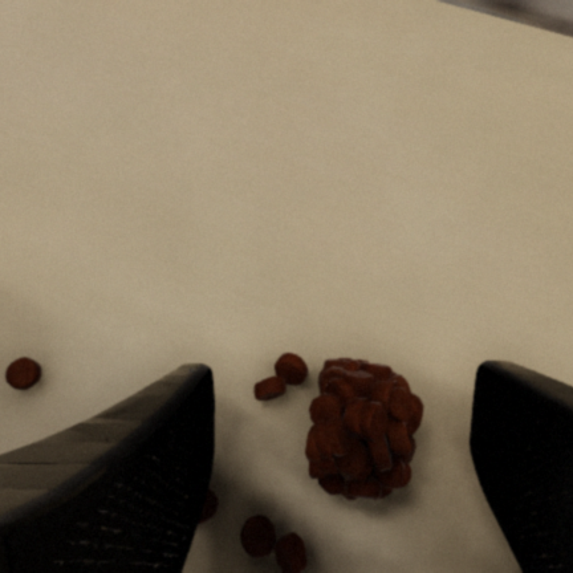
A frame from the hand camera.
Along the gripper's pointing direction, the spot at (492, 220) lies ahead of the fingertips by 53 millimeters.
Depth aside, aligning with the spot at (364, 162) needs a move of 10 millimeters to the right and 47 millimeters up.
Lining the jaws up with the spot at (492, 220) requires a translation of 46 millimeters to the right and 31 millimeters up.
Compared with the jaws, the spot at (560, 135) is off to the right.
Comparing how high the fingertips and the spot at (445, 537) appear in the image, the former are higher.
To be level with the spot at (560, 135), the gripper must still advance 76 millimeters.
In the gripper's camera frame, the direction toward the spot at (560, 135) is up.
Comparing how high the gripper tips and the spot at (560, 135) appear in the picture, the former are lower.
